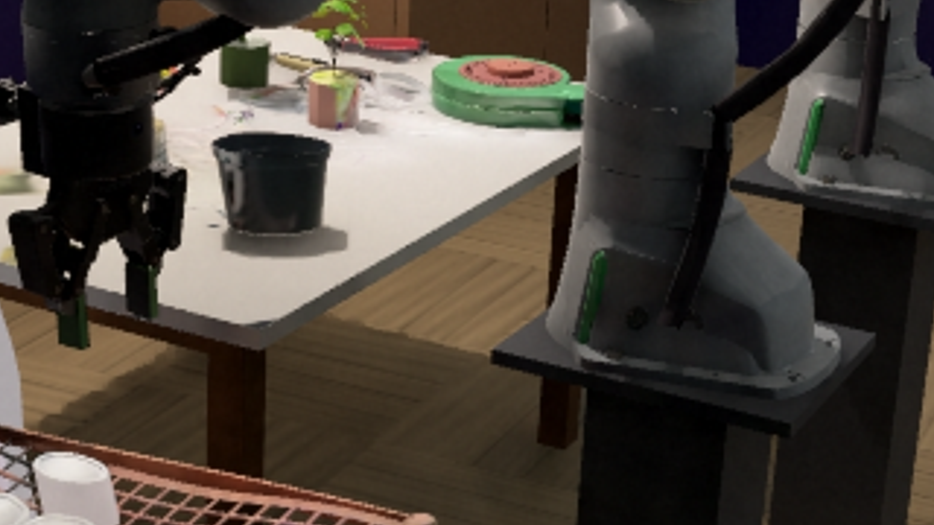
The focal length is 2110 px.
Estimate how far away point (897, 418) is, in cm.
205.1
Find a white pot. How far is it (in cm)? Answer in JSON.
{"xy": [74, 482], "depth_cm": 141.9}
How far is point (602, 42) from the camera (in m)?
1.532
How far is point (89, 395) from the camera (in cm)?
240.3
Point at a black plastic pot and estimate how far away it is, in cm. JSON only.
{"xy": [287, 196], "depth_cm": 176.3}
